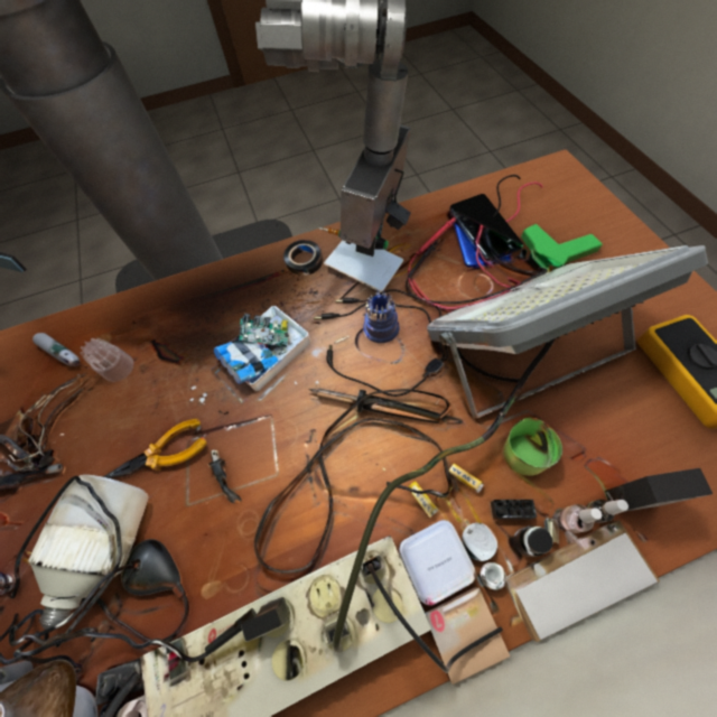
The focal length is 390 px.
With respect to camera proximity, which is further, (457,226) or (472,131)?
(472,131)

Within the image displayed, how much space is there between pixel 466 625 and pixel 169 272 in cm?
78.1

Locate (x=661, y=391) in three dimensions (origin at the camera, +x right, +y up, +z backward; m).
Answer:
(0.427, -0.047, -0.552)

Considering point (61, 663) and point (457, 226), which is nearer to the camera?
point (61, 663)

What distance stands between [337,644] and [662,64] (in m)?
2.287

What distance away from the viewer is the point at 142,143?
609 millimetres

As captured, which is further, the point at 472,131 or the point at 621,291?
the point at 472,131

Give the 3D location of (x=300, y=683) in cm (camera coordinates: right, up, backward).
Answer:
(-5.7, -32.4, -39.0)

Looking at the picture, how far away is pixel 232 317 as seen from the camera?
65.4 cm

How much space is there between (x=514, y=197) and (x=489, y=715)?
760mm

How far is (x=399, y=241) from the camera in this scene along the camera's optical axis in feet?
2.339

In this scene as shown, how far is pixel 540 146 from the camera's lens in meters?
1.960

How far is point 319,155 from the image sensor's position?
79.77 inches

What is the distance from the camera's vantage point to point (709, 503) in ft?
1.580

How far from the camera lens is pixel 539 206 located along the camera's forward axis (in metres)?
0.734

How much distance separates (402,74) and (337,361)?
14.44 inches

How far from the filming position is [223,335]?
63.8cm
